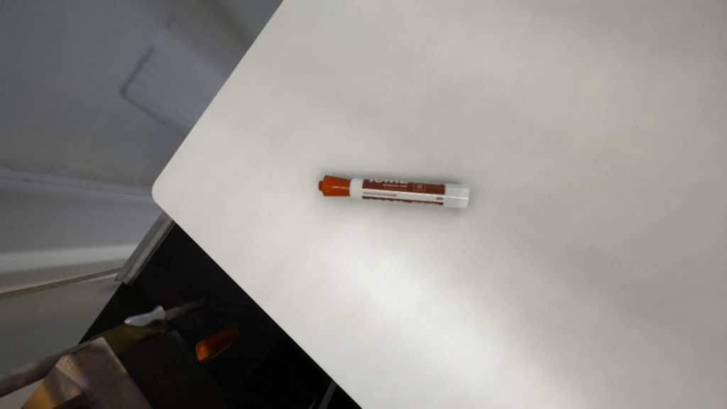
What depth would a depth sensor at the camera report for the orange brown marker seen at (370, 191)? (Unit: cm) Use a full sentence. The distance between the lens and the orange brown marker seen at (370, 191) is 18.7 cm.
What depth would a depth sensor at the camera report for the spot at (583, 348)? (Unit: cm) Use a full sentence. The distance between the lens and the spot at (583, 348) is 16.6 cm.
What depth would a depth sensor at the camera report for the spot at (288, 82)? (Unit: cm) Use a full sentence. The distance between the lens and the spot at (288, 82) is 23.1 cm.
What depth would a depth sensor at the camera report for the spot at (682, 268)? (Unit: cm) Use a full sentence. The distance between the lens and the spot at (682, 268) is 16.0 cm.
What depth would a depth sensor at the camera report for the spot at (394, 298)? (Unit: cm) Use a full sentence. The distance between the lens and the spot at (394, 298) is 19.4 cm.
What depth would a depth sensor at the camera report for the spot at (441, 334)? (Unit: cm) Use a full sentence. The distance between the lens and the spot at (441, 334) is 18.4 cm.
